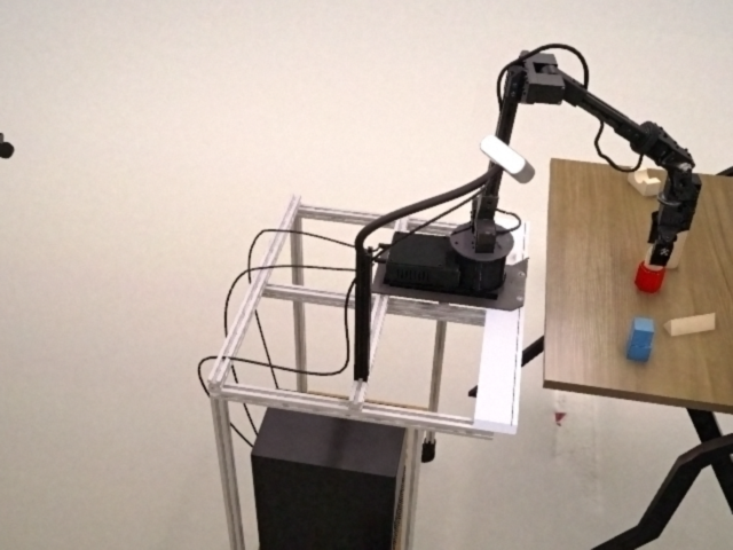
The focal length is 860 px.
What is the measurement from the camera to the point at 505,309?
54.55 inches

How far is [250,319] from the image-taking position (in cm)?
138.2

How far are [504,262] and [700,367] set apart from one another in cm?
33.1

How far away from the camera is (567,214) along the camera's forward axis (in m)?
1.582

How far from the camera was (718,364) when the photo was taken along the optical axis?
1284 millimetres

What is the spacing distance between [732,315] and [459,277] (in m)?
0.435

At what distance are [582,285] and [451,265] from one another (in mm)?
224

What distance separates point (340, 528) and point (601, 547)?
45.0cm

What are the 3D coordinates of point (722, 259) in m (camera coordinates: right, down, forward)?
(0.613, -0.027, 1.486)

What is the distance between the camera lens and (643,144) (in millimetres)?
1242

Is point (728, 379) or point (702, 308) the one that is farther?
point (702, 308)

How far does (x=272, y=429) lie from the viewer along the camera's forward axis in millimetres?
1492

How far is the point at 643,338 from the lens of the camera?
1.263 m

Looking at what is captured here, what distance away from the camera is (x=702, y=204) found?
5.305 ft

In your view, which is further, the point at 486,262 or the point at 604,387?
the point at 486,262

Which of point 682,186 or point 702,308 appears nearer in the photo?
point 682,186

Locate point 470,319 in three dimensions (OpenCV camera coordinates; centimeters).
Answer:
(17.1, 7.3, 142.2)
